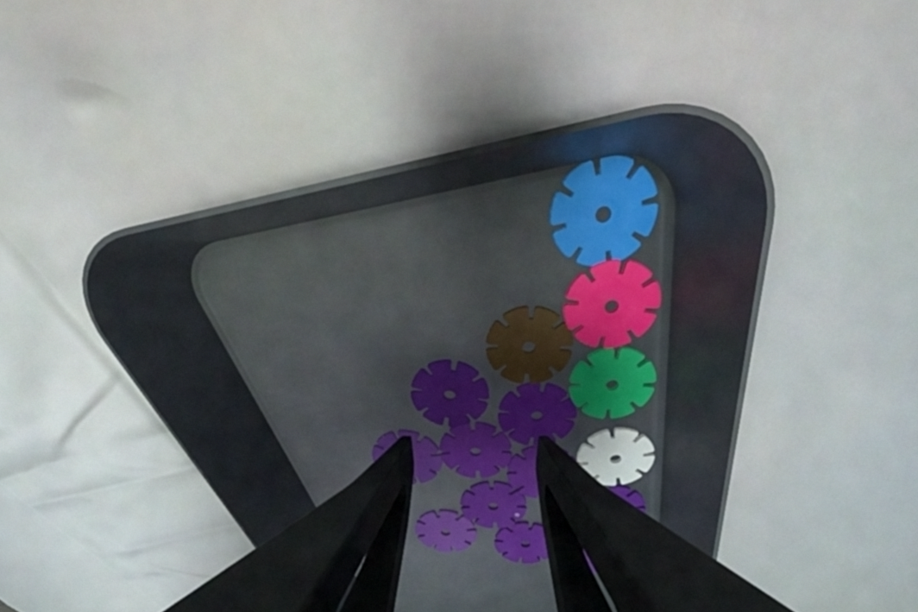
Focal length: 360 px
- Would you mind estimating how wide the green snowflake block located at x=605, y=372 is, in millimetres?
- 33 mm
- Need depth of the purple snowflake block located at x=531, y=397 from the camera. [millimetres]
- 145 mm
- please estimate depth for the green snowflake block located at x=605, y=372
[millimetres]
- 137 mm
